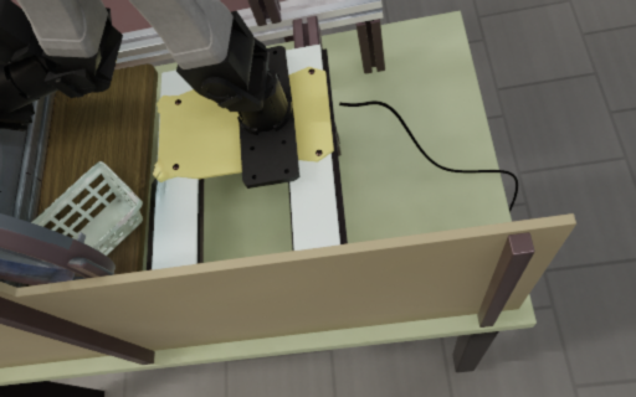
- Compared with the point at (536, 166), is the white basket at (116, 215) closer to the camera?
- Yes
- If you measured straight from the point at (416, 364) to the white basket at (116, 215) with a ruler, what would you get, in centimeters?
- It comes to 97 centimeters.
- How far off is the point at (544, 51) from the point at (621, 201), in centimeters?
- Close to 56 centimeters.
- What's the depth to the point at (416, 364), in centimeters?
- I'd say 149 centimeters.
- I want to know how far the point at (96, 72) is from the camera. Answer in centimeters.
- About 59 centimeters.
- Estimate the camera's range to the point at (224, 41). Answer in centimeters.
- Roughly 56 centimeters.
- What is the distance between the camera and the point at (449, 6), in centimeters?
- About 195 centimeters.
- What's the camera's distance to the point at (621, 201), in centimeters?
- About 157 centimeters.
